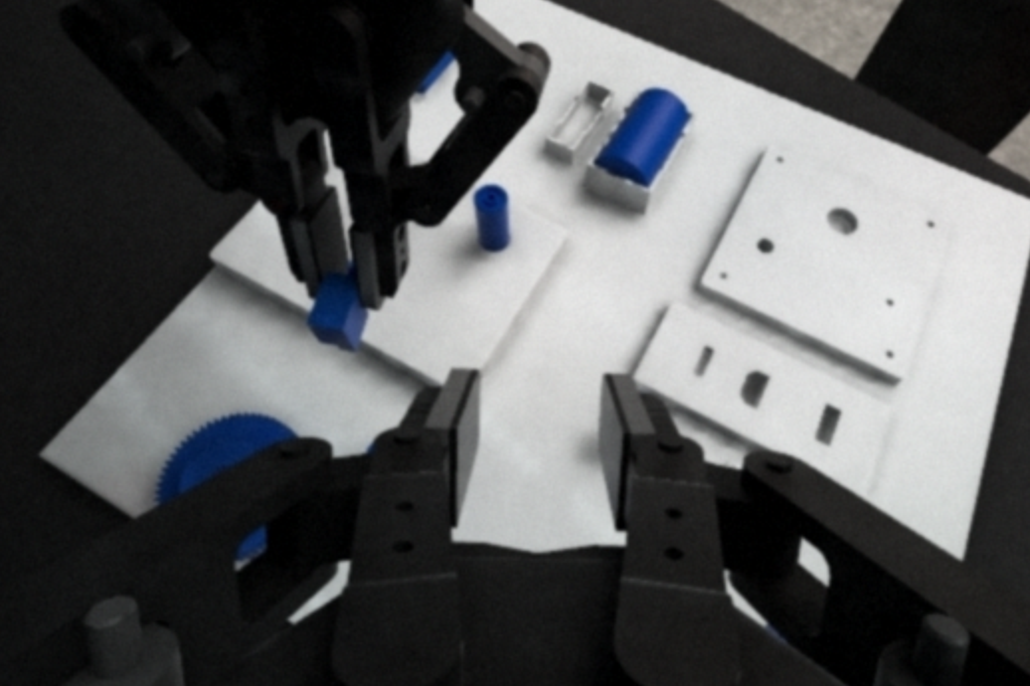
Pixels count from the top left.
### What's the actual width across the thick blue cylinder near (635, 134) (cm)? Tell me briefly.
The thick blue cylinder near (635, 134) has a width of 3.3 cm.

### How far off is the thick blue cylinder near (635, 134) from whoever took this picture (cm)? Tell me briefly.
The depth of the thick blue cylinder near (635, 134) is 33.9 cm.

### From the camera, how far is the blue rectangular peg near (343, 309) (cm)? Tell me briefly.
The z-distance from the camera to the blue rectangular peg near (343, 309) is 21.5 cm.

